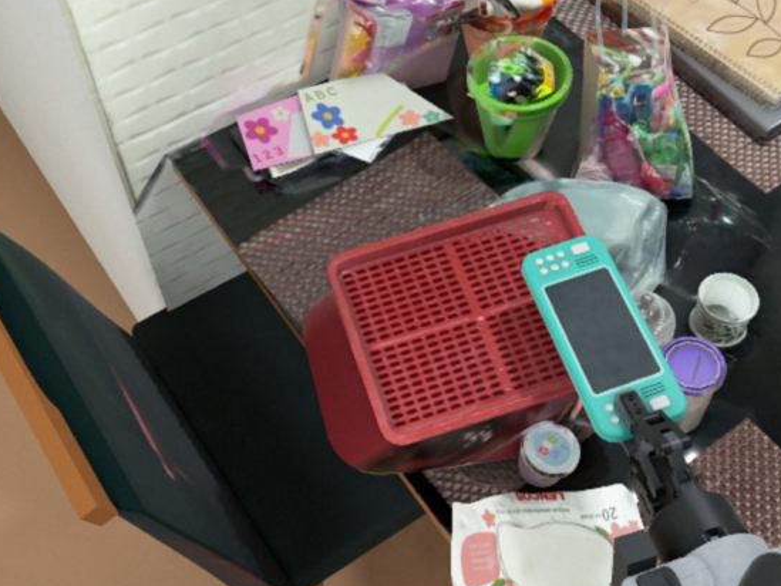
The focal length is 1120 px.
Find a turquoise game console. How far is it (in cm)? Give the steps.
Location: (595, 353)
Edge pixels: (560, 357), (644, 318)
Apparent size = √((644 − 560)² + (357 − 318)²) = 93 px
Physical size ≈ 9.1 cm
Depth = focal length × physical size ÷ apparent size = 1120 × 9.1 ÷ 93 = 109.6 cm
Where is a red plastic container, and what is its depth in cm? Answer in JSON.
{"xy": [433, 352], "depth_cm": 115.2}
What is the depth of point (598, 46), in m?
1.303
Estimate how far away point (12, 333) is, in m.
1.173
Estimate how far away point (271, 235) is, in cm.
139.1
